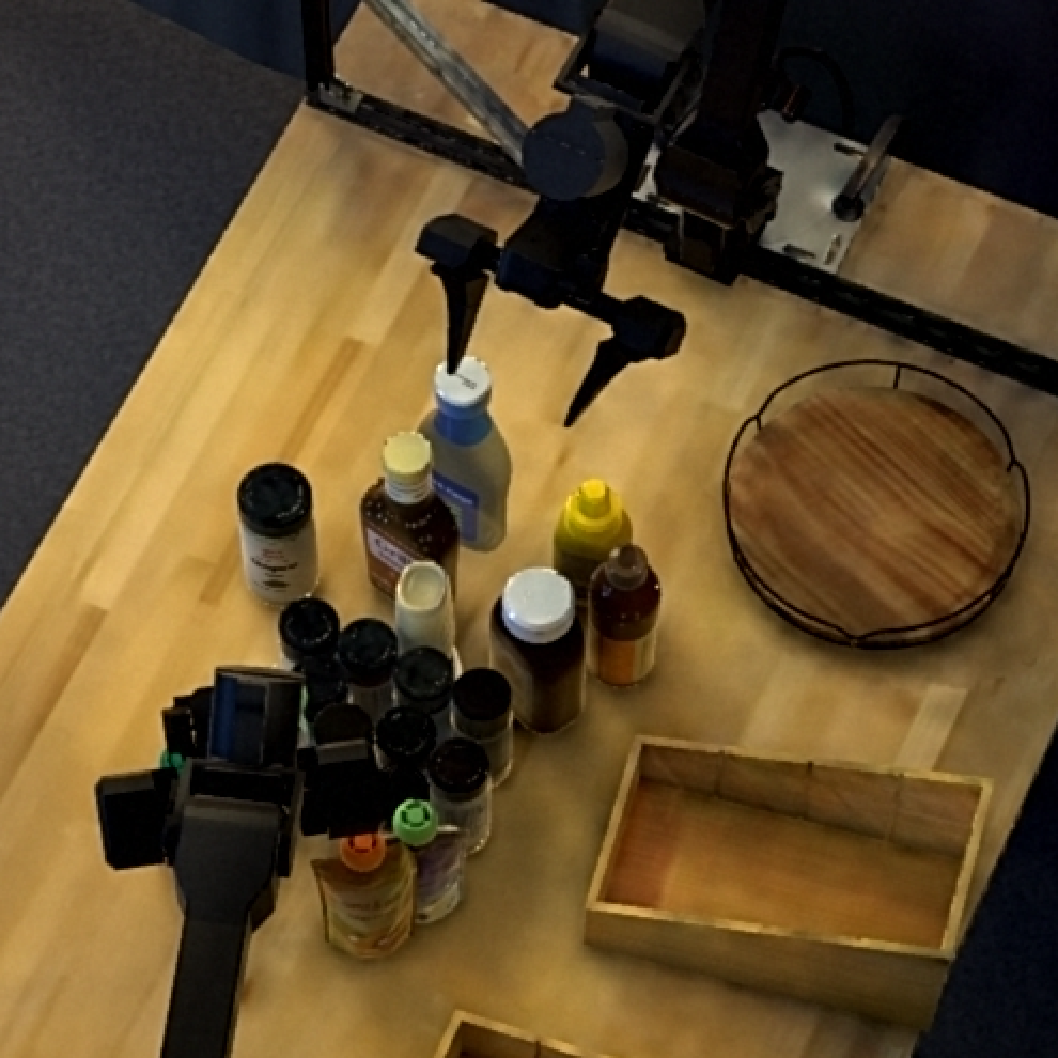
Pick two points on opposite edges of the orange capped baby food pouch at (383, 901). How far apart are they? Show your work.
True span ≈ 6.8 cm
Opposite edges: (323, 913), (416, 895)
Span in the image = sqrt((416 - 323)^2 + (913 - 895)^2) = 95 px
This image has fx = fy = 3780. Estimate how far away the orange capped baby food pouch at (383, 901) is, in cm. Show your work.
Distance from the camera = focal length * true span / span in the image = 3780 * 6.8 / 95 = 270.6 cm
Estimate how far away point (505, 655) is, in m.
2.768
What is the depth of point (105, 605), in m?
2.861
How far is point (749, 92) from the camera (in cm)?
281.5
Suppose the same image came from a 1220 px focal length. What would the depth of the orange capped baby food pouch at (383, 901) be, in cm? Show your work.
Distance from the camera = focal length * true span / span in the image = 1220 * 6.8 / 95 = 87.3 cm
